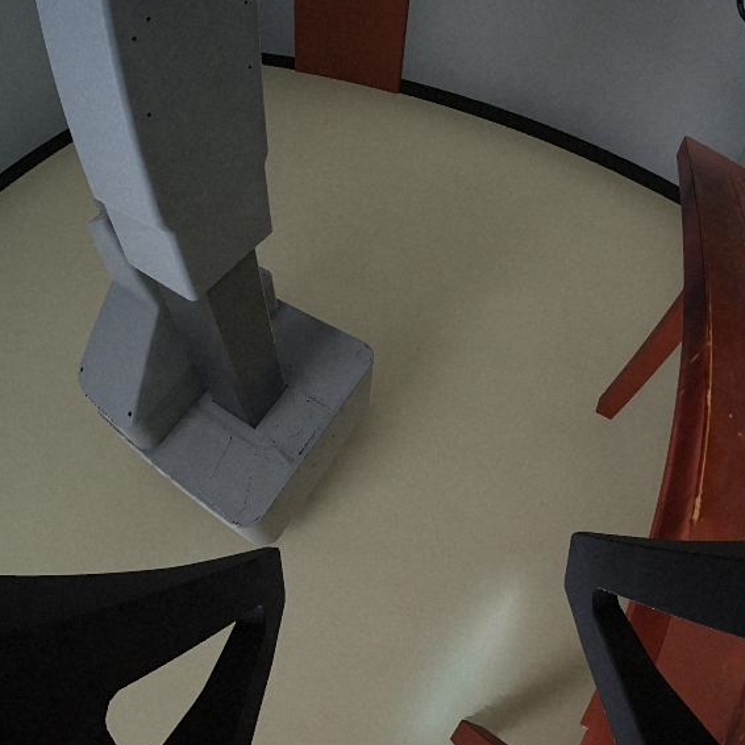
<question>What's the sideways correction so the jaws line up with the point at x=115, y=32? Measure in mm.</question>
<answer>234 millimetres to the left</answer>
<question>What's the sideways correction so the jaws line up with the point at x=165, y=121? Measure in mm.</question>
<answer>227 millimetres to the left</answer>
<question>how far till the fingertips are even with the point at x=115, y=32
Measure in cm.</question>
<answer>16.4 centimetres</answer>
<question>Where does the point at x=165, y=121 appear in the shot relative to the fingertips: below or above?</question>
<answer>above</answer>
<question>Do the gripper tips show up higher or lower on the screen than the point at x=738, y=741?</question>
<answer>higher</answer>
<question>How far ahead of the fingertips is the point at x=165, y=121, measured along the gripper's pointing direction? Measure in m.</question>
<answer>0.262 metres</answer>
